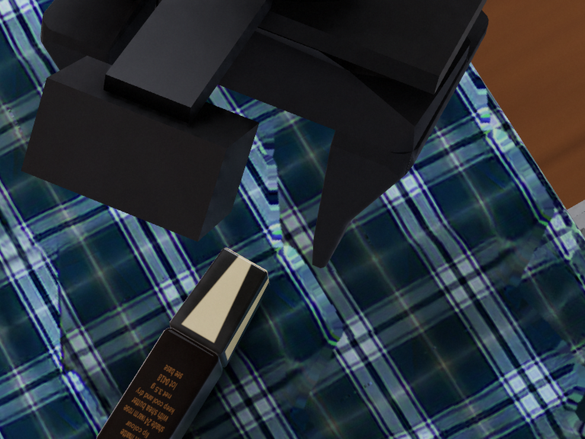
[request] Straight-line distance, the surface at 357,152 to the surface at 75,313?
A: 0.18 metres B: 0.12 metres
[reply] A
[request] Of the surface at 149,128 and the surface at 75,313, which has the smaller depth?
A: the surface at 75,313 B: the surface at 149,128
[reply] B
[request] Can you measure the surface at 50,404 to the surface at 149,128?
A: 0.16 metres B: 0.23 metres C: 0.11 metres
[reply] B
[request] Which of the surface at 167,225 and the surface at 50,404 is at the front, depth-wise?
A: the surface at 167,225 B: the surface at 50,404
[reply] A
[request] Quick check: how far is the surface at 158,188 from the surface at 420,402?
A: 0.13 metres B: 0.66 metres C: 0.22 metres D: 0.38 metres
[reply] C
[request] In this picture, how far from the camera is the surface at 357,152?
A: 0.76 metres B: 1.61 metres C: 0.52 metres D: 1.10 metres
[reply] C
[request] Estimate depth: the surface at 420,402.
A: 1.37 metres B: 0.65 metres C: 0.31 metres D: 0.15 metres
[reply] B
[request] Let me know the depth of the surface at 158,188.
A: 0.67 metres B: 0.45 metres C: 0.31 metres D: 0.99 metres
[reply] B
